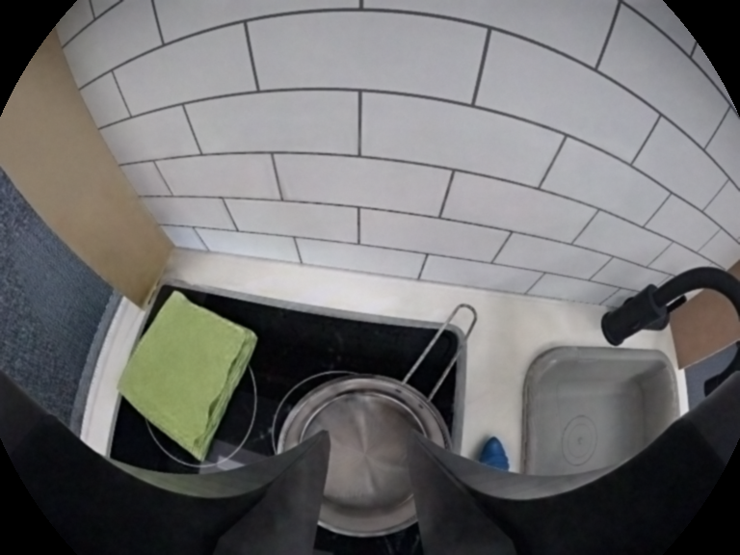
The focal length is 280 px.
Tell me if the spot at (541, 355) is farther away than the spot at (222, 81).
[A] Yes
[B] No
[A]
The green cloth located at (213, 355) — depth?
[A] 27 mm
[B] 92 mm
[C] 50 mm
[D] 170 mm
[D]
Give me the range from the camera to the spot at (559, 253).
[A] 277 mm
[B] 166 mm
[B]
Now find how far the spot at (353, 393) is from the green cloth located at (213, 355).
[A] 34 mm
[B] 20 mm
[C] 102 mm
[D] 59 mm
[C]
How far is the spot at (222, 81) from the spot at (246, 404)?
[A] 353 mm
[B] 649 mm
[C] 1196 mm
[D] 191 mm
[D]
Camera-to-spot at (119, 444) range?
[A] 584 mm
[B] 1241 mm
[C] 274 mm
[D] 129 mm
[D]
